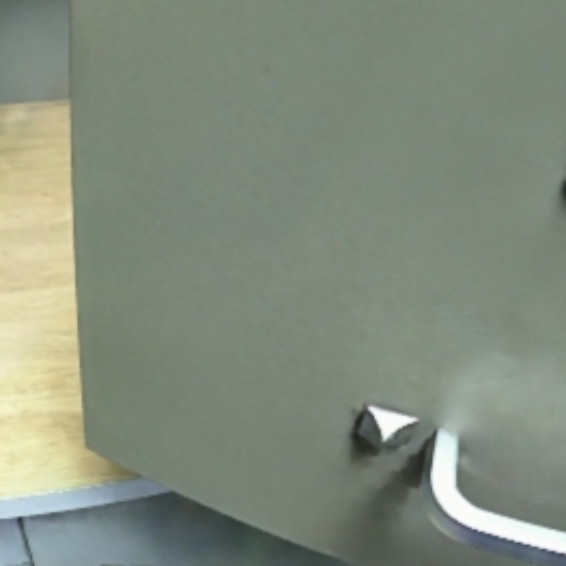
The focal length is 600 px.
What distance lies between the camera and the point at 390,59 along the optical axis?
12.2 cm

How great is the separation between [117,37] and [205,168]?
4.1 centimetres

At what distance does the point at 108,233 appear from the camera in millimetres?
178

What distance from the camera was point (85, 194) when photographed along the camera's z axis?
17.2cm

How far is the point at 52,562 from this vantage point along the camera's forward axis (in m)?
0.48

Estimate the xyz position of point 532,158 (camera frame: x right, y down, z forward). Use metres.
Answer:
(0.056, -0.025, 0.125)

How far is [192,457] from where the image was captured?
0.754 ft

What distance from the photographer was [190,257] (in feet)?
0.56

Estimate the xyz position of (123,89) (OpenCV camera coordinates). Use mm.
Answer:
(-41, -50, 147)

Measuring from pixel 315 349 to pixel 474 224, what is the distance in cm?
6.1

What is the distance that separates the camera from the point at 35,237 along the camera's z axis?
0.57m

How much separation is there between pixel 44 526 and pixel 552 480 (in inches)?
15.40

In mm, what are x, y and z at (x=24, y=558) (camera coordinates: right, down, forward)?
(-207, 248, 456)

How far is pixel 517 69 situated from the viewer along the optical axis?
115 millimetres

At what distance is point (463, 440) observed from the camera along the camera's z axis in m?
0.18
